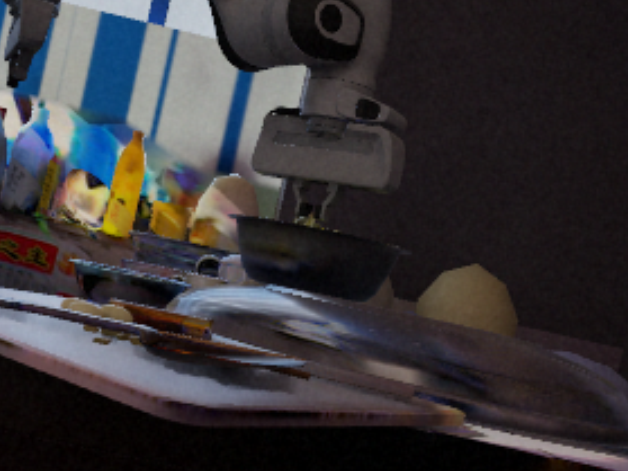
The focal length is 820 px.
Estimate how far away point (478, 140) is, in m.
1.86
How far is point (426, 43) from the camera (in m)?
1.85
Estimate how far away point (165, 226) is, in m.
1.82
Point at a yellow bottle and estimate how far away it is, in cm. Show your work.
Location: (127, 174)
Edge pixels: (114, 235), (139, 131)
Span in the image = √((139 - 114)² + (235 - 131)²) = 107 px
Real span ≈ 24.1 cm
Depth = focal length · real span / span in the image = 820 · 24.1 / 107 = 184.7 cm
